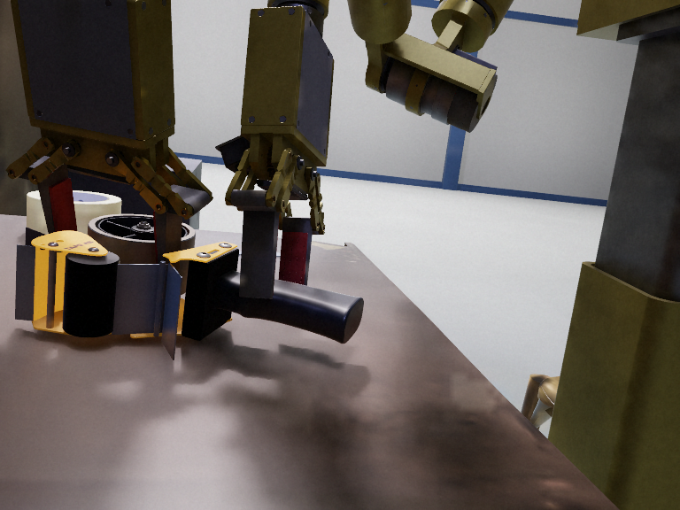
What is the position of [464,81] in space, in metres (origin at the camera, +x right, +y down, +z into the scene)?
(0.140, -0.194, 0.703)

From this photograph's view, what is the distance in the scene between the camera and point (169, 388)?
0.39 metres

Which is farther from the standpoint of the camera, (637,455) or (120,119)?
(637,455)

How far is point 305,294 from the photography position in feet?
1.51

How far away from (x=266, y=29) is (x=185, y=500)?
0.32m

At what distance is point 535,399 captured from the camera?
4.490ft

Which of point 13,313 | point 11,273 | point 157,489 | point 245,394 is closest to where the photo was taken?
point 157,489

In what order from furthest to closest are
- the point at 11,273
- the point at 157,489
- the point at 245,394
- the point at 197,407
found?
the point at 11,273, the point at 245,394, the point at 197,407, the point at 157,489

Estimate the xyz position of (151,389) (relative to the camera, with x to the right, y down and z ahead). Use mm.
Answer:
(-117, 84, 390)

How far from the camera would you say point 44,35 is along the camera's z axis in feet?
1.31

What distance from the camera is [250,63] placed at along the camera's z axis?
446mm

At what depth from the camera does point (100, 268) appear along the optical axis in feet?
1.38

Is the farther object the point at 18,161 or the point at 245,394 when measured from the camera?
the point at 18,161

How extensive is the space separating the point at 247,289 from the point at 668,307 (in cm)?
31.6

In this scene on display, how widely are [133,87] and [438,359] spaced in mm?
301

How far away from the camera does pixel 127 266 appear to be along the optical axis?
0.43 meters

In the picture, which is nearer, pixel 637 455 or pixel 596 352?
pixel 637 455

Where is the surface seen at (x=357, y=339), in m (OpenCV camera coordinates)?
(0.014, 0.071, 0.525)

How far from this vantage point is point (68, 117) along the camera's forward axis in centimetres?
42.2

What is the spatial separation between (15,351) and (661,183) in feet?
1.62

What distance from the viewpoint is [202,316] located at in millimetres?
459

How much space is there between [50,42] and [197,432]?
0.26m

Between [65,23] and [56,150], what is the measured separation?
95 mm
